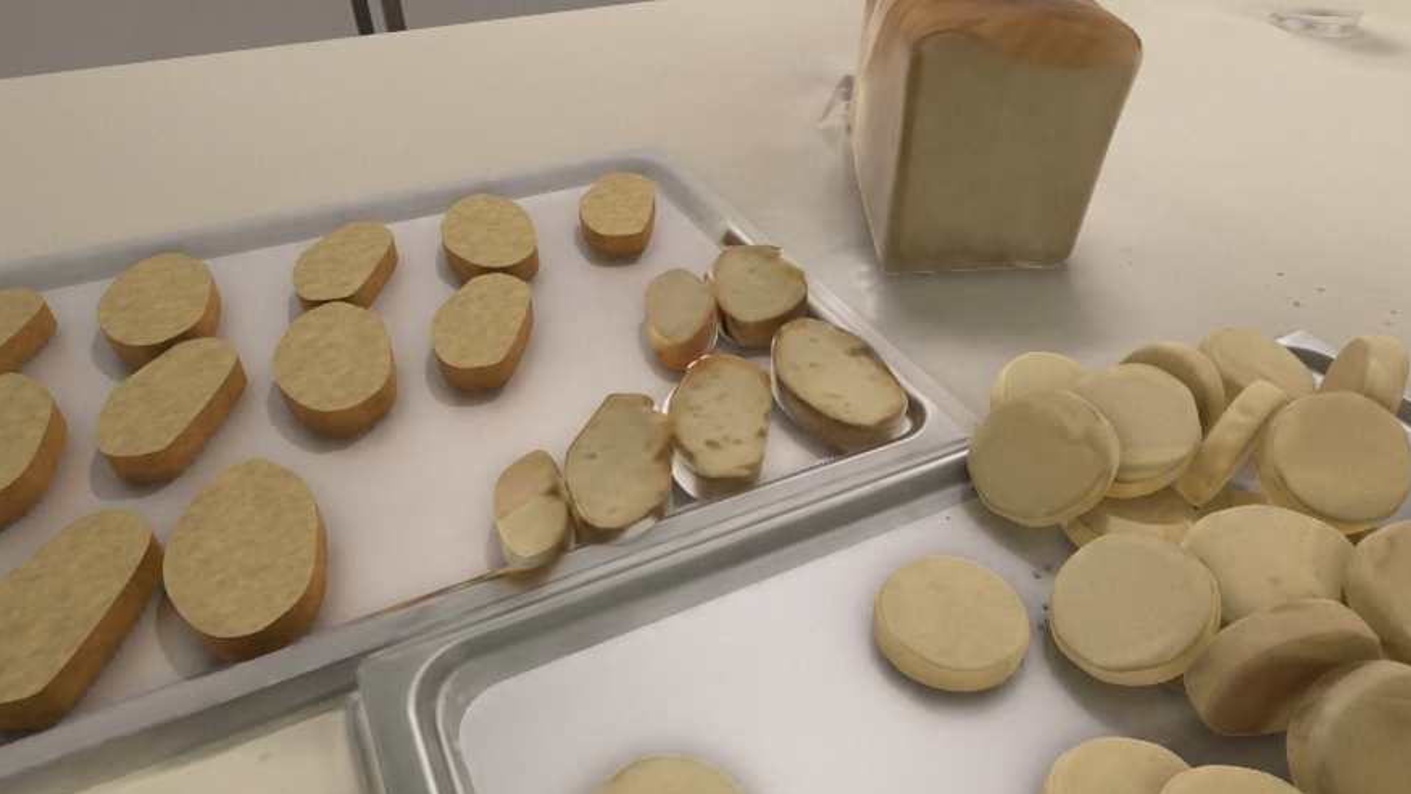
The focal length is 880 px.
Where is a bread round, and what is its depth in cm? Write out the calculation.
Location: (1155, 628)
Edges: (1080, 667), (1184, 548)
Span in pixels = sqrt((1184 - 1080)^2 + (667 - 548)^2) = 158 px
Physical span ≈ 5.2 cm
Distance = focal length * physical span / span in pixels = 880 * 5.2 / 158 = 29.0 cm
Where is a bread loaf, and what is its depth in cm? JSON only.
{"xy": [1031, 107], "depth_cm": 45.0}
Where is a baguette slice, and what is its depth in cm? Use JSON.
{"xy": [218, 549], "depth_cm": 31.7}
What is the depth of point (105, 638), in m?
0.30
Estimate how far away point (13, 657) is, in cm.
28.2
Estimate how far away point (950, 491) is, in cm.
36.4
